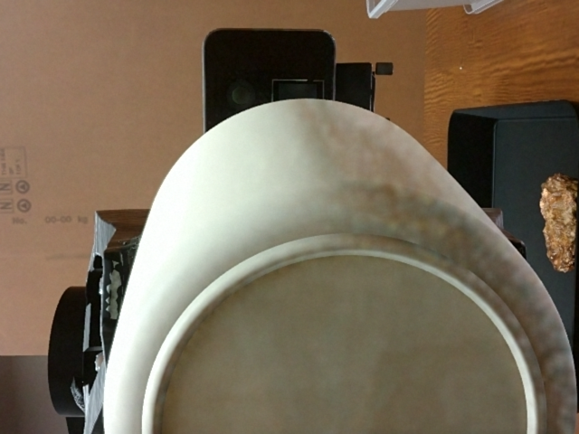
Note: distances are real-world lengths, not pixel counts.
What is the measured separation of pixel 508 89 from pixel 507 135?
0.131ft

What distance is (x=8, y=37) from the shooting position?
87.7cm

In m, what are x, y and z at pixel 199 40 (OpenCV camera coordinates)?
(-0.117, -0.231, 0.884)

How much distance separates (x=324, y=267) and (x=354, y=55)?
85.0cm

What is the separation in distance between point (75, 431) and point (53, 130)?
67.5 cm

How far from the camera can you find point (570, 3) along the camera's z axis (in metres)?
0.468

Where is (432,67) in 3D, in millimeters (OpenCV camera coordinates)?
(181, -189, 855)

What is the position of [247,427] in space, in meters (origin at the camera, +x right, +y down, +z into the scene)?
(-0.005, 0.024, 0.077)

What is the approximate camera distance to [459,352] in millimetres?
76

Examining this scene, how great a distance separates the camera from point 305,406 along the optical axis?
0.076m

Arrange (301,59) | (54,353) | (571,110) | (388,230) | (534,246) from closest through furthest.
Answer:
(388,230) < (301,59) < (54,353) < (571,110) < (534,246)

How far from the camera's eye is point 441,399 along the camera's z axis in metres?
0.077

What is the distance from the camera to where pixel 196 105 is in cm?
89.9

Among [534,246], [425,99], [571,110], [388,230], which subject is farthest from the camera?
[425,99]

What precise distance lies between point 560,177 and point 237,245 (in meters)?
0.394

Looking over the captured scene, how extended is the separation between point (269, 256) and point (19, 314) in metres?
0.959

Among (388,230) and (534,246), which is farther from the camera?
(534,246)

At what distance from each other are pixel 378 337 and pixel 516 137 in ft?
1.741

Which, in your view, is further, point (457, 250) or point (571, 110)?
point (571, 110)

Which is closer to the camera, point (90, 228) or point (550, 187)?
point (550, 187)

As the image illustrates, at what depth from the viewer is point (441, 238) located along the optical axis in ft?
0.244

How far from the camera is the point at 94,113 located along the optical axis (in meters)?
0.898

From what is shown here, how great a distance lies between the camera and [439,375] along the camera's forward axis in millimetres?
76
